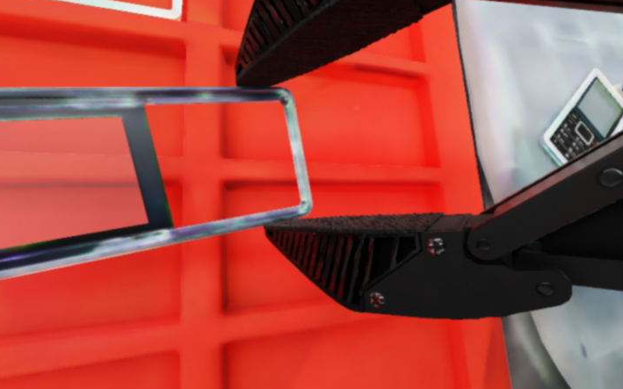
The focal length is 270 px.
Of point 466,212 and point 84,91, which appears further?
point 466,212

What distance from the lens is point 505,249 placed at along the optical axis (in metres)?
0.053

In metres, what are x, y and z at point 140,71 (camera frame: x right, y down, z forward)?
(-0.098, -0.070, 0.183)

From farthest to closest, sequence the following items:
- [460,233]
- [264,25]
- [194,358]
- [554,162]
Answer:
[554,162]
[194,358]
[264,25]
[460,233]

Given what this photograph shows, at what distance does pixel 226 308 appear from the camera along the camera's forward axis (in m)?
0.148

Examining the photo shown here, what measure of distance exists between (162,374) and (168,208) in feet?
0.307

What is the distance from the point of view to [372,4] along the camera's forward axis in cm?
7.6

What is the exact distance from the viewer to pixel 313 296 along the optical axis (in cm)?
16.0

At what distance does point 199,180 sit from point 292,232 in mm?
80

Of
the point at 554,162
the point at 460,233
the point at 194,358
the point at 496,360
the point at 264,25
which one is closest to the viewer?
the point at 460,233

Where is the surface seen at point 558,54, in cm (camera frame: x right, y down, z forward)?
(23.7, -13.1, 23.7)

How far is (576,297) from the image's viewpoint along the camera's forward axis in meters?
0.165

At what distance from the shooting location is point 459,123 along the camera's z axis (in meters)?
0.196

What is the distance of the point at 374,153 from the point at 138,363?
0.183 meters

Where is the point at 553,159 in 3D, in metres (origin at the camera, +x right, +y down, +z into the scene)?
(0.202, -0.028, 0.200)

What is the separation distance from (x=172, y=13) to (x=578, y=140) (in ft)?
1.043

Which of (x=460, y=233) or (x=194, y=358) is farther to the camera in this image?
(x=194, y=358)

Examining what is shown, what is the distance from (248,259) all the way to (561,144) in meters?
0.259

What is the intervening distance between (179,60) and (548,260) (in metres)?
0.213

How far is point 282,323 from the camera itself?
0.140 metres

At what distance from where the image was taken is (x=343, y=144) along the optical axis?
0.191 metres

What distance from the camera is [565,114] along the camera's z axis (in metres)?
0.209

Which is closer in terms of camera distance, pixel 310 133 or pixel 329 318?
pixel 329 318
